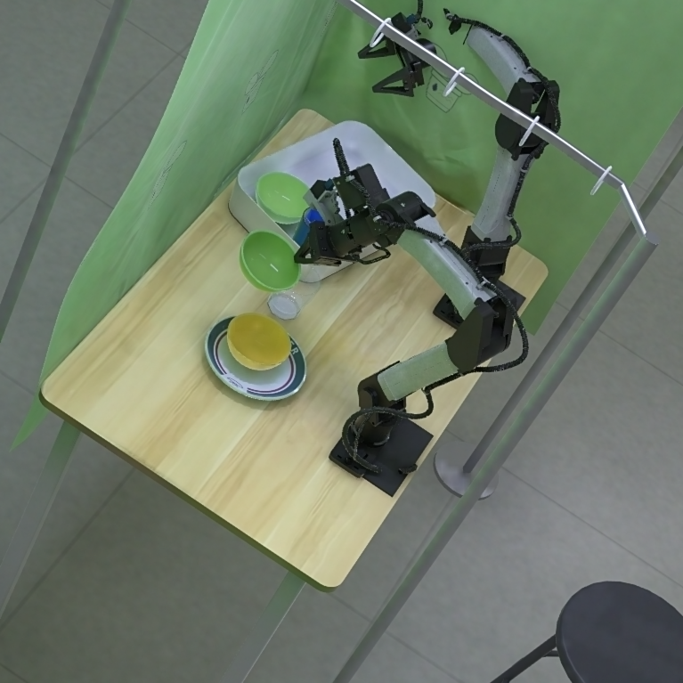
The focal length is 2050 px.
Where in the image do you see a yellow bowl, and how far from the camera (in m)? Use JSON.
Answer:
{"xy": [260, 343], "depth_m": 3.671}

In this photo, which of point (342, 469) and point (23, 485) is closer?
point (342, 469)

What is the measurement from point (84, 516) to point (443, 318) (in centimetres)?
89.9

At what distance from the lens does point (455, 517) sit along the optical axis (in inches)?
120.16

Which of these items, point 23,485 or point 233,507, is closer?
point 233,507

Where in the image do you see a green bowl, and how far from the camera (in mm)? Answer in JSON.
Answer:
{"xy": [264, 264], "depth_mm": 3569}

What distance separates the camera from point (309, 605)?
14.142 feet

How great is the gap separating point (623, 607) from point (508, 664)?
1.571 feet

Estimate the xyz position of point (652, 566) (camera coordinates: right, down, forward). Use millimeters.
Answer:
(718, 521, 4740)

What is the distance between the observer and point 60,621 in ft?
13.335

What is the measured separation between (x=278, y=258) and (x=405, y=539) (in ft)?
3.733

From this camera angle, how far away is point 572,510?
476.1 centimetres

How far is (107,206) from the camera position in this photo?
190.63 inches

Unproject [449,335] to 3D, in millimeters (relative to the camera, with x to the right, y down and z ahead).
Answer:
(205, -12, 3897)

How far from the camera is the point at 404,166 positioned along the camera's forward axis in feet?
13.299

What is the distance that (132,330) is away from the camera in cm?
361.3

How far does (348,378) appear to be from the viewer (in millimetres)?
3731

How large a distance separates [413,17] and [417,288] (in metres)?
0.517
